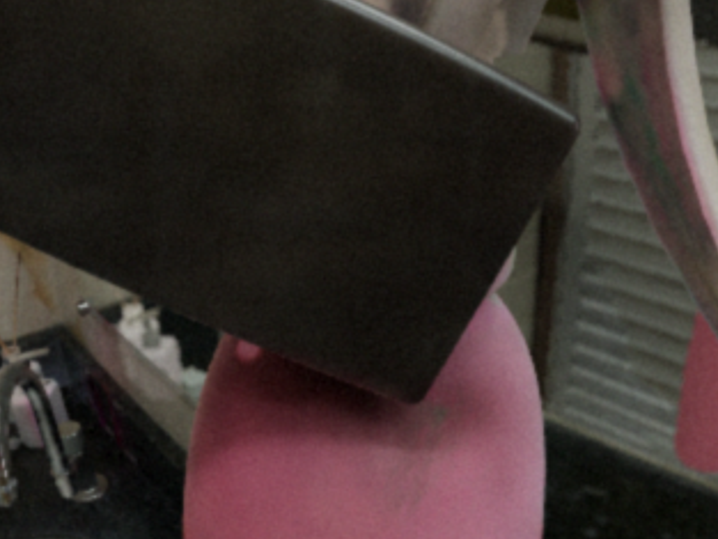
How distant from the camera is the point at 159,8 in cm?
4.0

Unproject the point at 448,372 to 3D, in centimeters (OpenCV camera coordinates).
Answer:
(0.9, 1.0, 6.2)

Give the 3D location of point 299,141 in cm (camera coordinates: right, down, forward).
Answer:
(-0.4, -0.9, 4.4)

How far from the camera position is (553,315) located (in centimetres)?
22.6

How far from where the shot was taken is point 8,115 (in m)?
0.043

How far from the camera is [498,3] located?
5.4 cm

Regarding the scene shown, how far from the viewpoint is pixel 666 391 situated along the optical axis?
197mm

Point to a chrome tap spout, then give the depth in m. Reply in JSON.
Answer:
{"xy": [1, 441], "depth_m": 0.430}

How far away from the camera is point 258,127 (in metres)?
0.043

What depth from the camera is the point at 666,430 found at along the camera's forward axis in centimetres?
20.0

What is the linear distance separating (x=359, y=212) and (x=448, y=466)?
27 millimetres

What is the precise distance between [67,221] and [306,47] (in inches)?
0.88

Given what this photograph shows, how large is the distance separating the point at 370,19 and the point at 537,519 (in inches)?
2.24

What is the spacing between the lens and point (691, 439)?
0.634 ft
